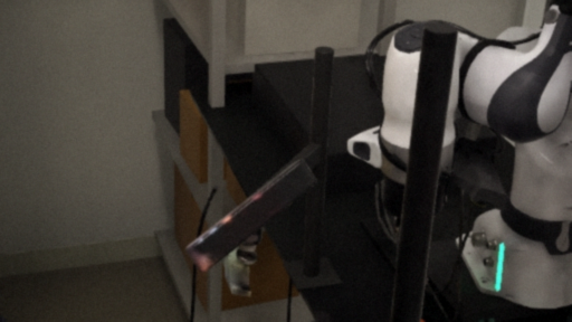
### Let me know the depth of the black stand at (x=425, y=143). Measure in m.
Depth: 0.80 metres.

### What's the camera depth reading for the point at (x=247, y=283)? Measure in m.
It's 1.18 metres away.

### checking depth order, the point at (x=553, y=220) or the point at (x=28, y=129) nearer the camera?
It's the point at (x=553, y=220).

### how far away is the point at (x=229, y=187) from the camera in this shot
Measure in m.
About 2.49 metres.

